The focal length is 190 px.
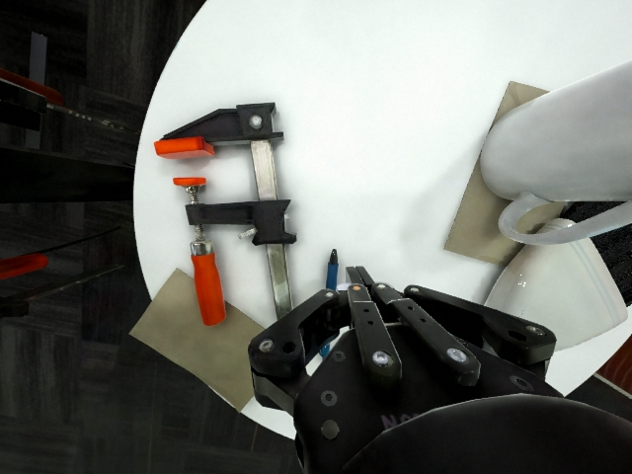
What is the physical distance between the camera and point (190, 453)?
121.2cm

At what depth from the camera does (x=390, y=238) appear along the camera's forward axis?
20.6 cm

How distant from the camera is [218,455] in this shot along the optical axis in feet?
4.019

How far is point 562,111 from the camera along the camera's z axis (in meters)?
0.128

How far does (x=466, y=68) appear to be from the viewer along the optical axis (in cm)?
17.3

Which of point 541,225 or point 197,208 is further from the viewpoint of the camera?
point 541,225

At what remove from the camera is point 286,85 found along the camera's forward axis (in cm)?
17.4

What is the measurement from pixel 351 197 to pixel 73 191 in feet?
1.436

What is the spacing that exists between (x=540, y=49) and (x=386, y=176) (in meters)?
0.170

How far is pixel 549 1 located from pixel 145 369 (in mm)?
1748

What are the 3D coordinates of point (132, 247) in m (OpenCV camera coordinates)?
(-0.887, 0.050, 0.922)

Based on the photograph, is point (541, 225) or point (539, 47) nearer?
point (539, 47)

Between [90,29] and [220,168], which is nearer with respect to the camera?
[220,168]

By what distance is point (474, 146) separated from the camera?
18.8 cm

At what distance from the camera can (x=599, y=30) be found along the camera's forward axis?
0.169 metres

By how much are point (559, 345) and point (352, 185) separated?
27.1 centimetres

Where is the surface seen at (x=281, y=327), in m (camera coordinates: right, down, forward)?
(-0.016, 0.041, 0.087)
